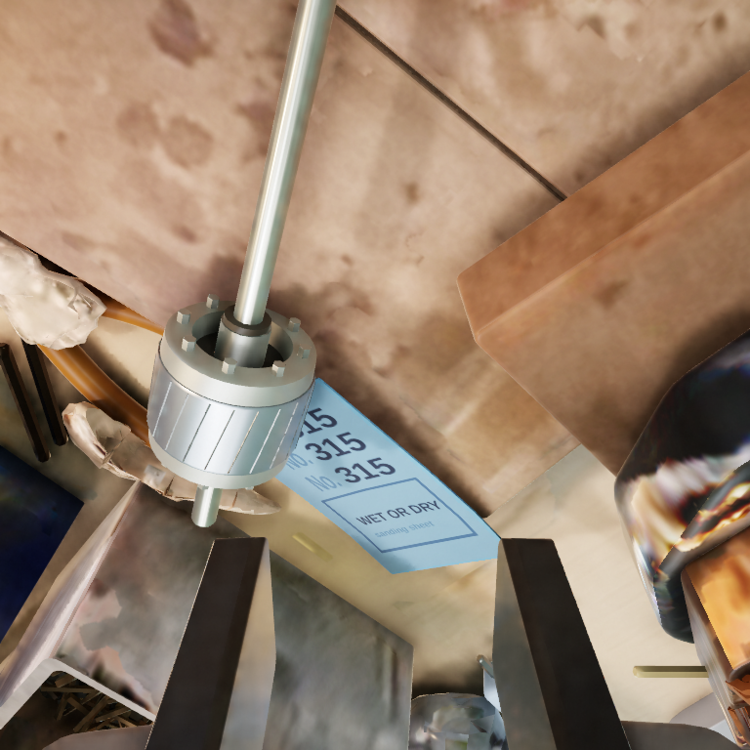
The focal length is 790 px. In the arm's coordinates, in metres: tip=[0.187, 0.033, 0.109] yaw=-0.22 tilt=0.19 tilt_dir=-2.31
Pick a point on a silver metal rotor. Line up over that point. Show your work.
Silver metal rotor: at (256, 412)
Going straight down, the gripper lands at: (424, 227)
Gap right in the image ≈ -0.041 m
Gap up in the image ≈ -0.035 m
Image right, in the arm's axes = (cos(yaw), sin(yaw)) = (cos(-0.22), sin(-0.22)) = (0.976, -0.218)
Image up, in the arm's axes = (-sin(yaw), cos(yaw)) = (0.218, 0.976)
Move = gap right × image right + gap up × image up = -0.041 × (0.976, -0.218) + (-0.035) × (0.218, 0.976) = (-0.048, -0.025) m
New position = tip + move = (0.187, 0.033) + (-0.048, -0.025) = (0.139, 0.008) m
Distance to move = √((-0.048)² + (-0.025)²) = 0.054 m
Lined up before the move (within 0.02 m)? 0.054 ≥ 0.02, so no
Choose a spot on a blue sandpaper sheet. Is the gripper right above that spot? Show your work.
Blue sandpaper sheet: at (390, 510)
Going straight down, the gripper lands at: (424, 227)
Gap right in the image ≈ -0.010 m
Gap up in the image ≈ -0.112 m
Image right, in the arm's axes = (cos(yaw), sin(yaw)) = (cos(-0.22), sin(-0.22)) = (0.976, -0.218)
Image up, in the arm's axes = (-sin(yaw), cos(yaw)) = (0.218, 0.976)
Move = gap right × image right + gap up × image up = -0.010 × (0.976, -0.218) + (-0.112) × (0.218, 0.976) = (-0.034, -0.107) m
New position = tip + move = (0.187, 0.033) + (-0.034, -0.107) = (0.153, -0.074) m
Distance to move = √((-0.034)² + (-0.107)²) = 0.112 m
Lined up (within 0.02 m)? 0.112 ≥ 0.02, so no
